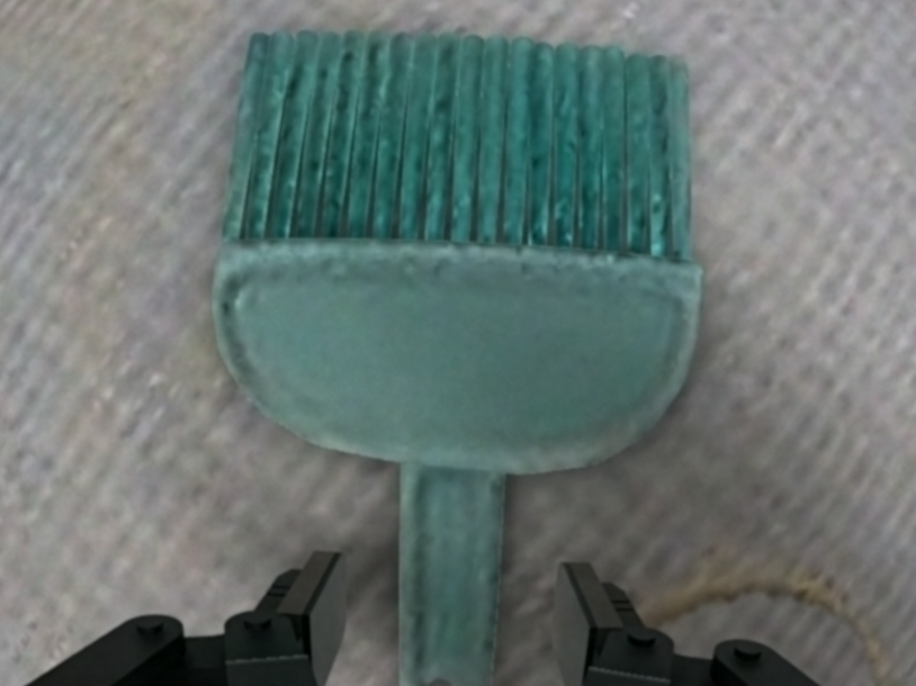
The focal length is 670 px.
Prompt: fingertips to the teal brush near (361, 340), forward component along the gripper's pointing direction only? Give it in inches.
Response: roughly 0.6in

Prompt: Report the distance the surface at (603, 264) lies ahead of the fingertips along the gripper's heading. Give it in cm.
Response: roughly 1.9cm

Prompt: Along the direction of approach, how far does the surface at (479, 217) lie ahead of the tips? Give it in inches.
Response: roughly 1.0in

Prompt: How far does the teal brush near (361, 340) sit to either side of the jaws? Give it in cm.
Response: left by 2.1cm

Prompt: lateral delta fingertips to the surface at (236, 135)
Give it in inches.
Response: left by 2.2in

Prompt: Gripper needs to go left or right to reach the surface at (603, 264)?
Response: right

